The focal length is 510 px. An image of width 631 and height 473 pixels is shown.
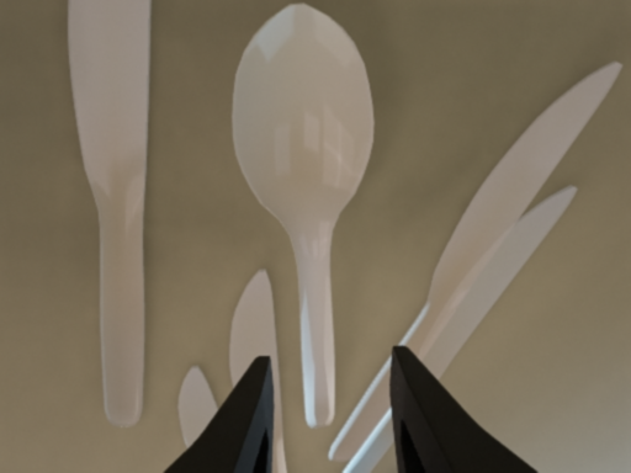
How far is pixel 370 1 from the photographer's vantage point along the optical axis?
0.108m

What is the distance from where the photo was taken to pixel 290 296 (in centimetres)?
15.2

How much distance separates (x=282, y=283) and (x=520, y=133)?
0.250ft

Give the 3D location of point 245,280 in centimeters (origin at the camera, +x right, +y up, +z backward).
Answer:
(-2.0, -1.3, -14.6)

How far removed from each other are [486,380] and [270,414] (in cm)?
11.0

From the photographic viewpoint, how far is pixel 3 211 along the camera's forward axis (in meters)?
0.123

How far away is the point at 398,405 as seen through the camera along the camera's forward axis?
10.2 centimetres

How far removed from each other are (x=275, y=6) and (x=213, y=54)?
0.016 metres

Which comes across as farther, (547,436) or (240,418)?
(547,436)

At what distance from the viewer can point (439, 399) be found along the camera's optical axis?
0.276 ft

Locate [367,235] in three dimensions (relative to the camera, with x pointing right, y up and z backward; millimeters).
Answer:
(15, 0, -143)

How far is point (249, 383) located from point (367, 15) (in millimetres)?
80

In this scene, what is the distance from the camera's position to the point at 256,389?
0.310 ft

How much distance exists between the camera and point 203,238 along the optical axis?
0.136 meters

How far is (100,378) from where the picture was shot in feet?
0.529

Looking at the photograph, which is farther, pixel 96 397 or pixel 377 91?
pixel 96 397

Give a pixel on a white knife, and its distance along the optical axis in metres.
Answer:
(117, 94), 0.110 metres

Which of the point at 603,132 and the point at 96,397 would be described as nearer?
the point at 603,132
